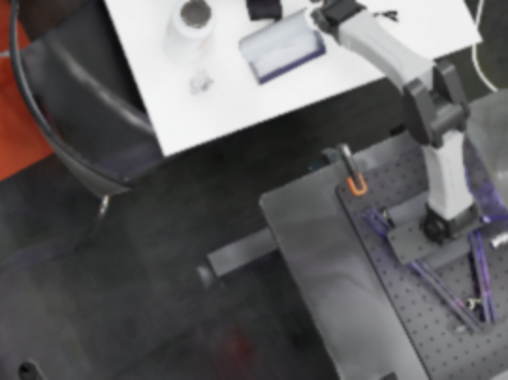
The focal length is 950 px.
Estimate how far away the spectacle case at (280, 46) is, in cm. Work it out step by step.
Actual span ≈ 16.7 cm
Edge pixels: (248, 63), (314, 30)
Apparent span = √((314 − 248)² + (63 − 30)²) = 74 px
Distance = focal length × actual span / apparent span = 950 × 16.7 / 74 = 214.4 cm
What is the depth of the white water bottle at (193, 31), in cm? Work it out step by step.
Actual span ≈ 9.0 cm
Edge pixels: (169, 19), (208, 39)
Apparent span = √((208 − 169)² + (39 − 19)²) = 44 px
Distance = focal length × actual span / apparent span = 950 × 9.0 / 44 = 194.3 cm
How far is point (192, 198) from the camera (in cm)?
271.0
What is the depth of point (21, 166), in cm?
269.6
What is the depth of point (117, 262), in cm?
265.3
